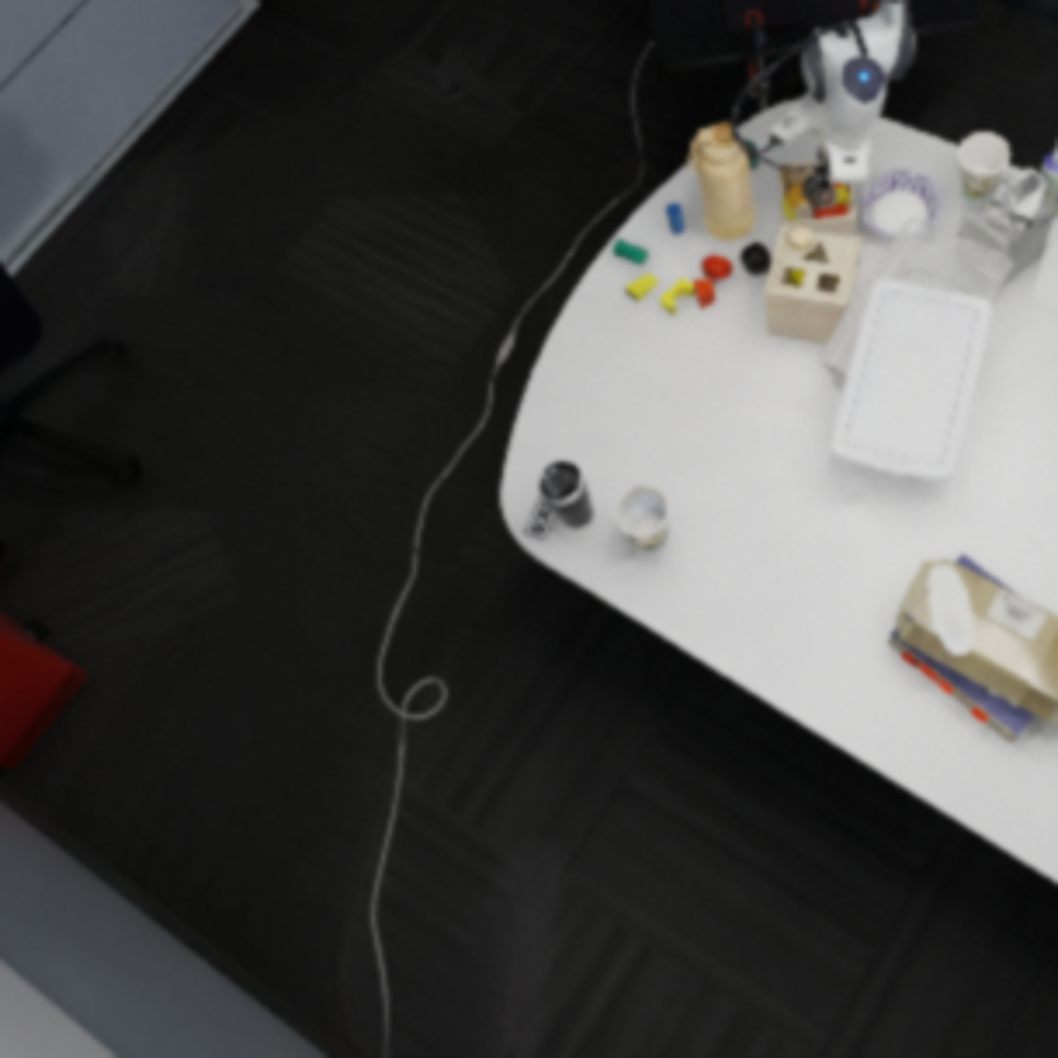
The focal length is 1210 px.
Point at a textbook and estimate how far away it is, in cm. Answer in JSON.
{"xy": [973, 695], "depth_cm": 183.5}
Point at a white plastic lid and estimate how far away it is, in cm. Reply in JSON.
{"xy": [920, 355], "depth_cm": 197.6}
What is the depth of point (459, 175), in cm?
323.2
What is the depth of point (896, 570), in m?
1.968
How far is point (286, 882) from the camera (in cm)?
256.3
